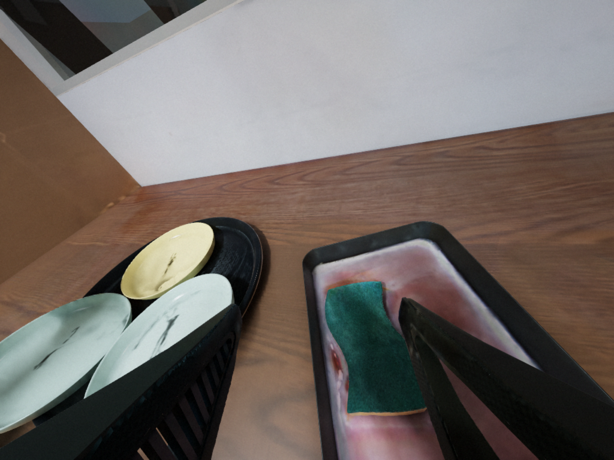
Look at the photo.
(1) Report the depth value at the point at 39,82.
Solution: approximately 630 mm
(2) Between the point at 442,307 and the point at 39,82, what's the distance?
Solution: approximately 1227 mm
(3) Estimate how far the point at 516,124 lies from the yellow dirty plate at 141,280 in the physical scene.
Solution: approximately 871 mm
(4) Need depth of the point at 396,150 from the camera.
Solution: approximately 515 mm
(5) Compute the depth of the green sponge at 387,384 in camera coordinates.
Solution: approximately 163 mm
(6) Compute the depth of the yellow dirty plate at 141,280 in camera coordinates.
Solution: approximately 387 mm
